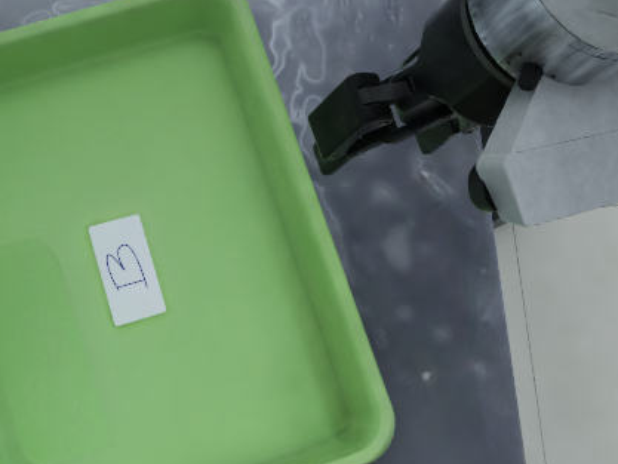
Query: For my depth test, please say which of the surface at x=309, y=438 and the surface at x=523, y=79 is the farther object. Answer in a sentence.
Result: It's the surface at x=309, y=438.
Query: I'd like the distance from the camera to the surface at x=280, y=119. Answer in centimetres. Tell me briefly.
Result: 80.9 cm.
Query: What's the depth of the surface at x=46, y=396 in this frame (centimetres)? Answer in a sentence.
Result: The surface at x=46, y=396 sits about 79.0 cm away.
Query: Tell me the distance from the viewpoint to the surface at x=214, y=460. Answer in centimetres. Tell me briefly.
Result: 79.3 cm or so.
Query: How much distance separates the camera from the surface at x=55, y=88 (centimetres)? Answer in a sentence.
Result: Its depth is about 84.2 cm.
